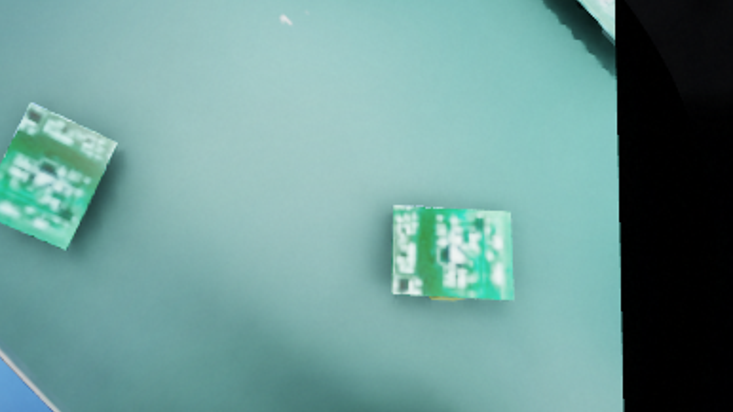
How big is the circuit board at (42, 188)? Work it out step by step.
Physical size ≈ 4.8 cm
Edge pixels: (22, 231), (74, 122)
Size in pixels = √((74 - 22)² + (231 - 122)²) = 121 px
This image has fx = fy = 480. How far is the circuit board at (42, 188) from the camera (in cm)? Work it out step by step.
Depth = focal length · physical size / size in pixels = 480 · 4.8 / 121 = 19.0 cm
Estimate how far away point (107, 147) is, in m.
0.195
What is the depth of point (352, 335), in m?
0.208
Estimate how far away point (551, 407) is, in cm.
20.7
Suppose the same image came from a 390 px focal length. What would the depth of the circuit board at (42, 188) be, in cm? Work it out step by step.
Depth = focal length · physical size / size in pixels = 390 · 4.8 / 121 = 15.5 cm
